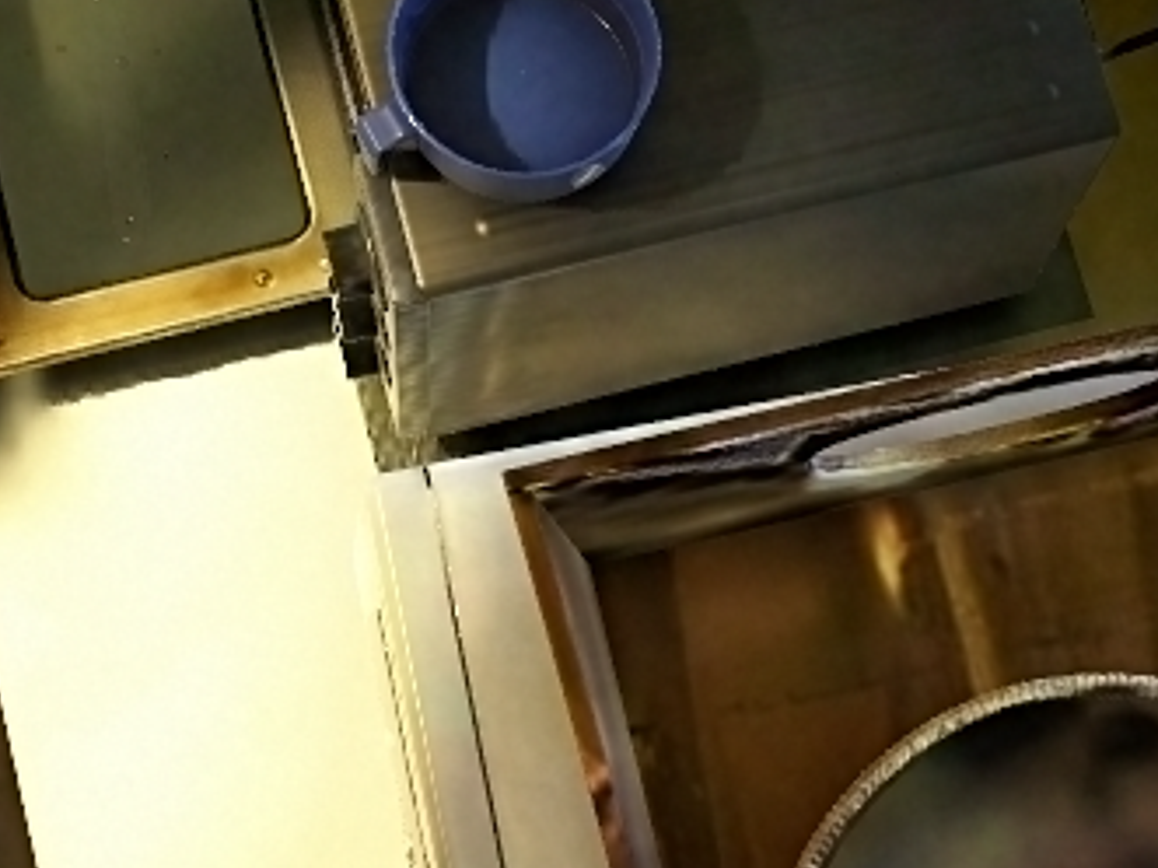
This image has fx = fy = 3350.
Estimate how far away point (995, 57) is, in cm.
138.1
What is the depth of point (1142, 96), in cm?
165.4
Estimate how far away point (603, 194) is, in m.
1.35
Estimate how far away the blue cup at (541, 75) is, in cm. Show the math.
Physical size ≈ 10.7 cm
Opposite edges: (388, 23), (645, 111)
Size in pixels = √((645 - 388)² + (111 - 23)²) = 272 px
Distance = focal length × physical size / size in pixels = 3350 × 10.7 / 272 = 131.8 cm
